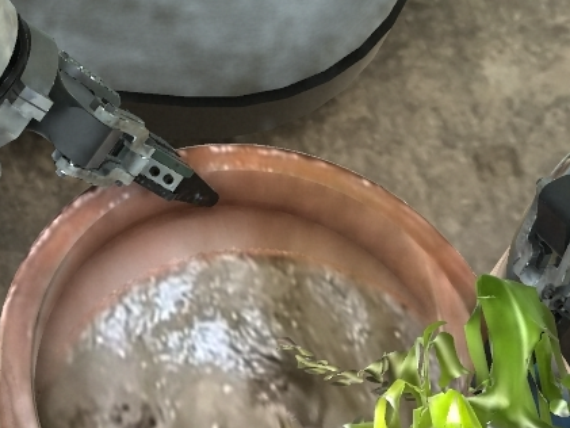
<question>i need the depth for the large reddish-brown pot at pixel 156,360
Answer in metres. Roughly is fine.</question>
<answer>1.4 metres.</answer>
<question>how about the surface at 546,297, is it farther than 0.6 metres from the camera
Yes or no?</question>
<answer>Yes.</answer>
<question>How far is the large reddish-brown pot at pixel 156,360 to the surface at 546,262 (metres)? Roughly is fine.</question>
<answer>0.2 metres.</answer>
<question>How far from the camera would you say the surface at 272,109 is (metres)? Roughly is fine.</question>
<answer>1.7 metres.</answer>
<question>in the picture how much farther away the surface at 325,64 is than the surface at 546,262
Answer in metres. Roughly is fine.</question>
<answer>0.2 metres.</answer>
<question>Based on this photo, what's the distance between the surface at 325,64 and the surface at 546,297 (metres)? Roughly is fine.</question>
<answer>0.3 metres.</answer>
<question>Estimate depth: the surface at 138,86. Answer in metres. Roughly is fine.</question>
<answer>1.6 metres.</answer>
